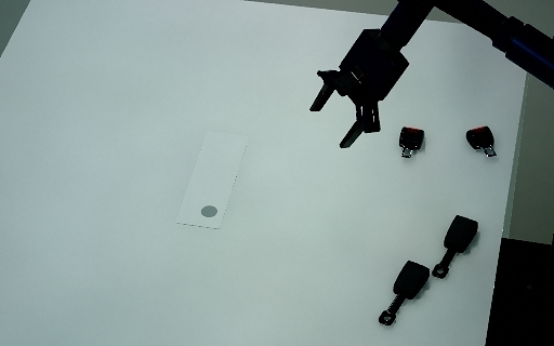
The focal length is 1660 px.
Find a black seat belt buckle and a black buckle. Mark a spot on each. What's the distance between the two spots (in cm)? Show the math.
Black seat belt buckle: pixel (410, 279), depth ≈ 332.0 cm
Black buckle: pixel (474, 135), depth ≈ 362.3 cm
Offset across the image ≈ 33.8 cm
Depth offset = 362.3 − 332.0 = 30.3 cm
Total distance = √(offset across the image² + depth offset²) = √(33.8² + 30.3²) = 45.4 cm
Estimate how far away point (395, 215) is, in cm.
349.1
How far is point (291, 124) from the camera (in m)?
3.698
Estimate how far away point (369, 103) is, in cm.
260.9
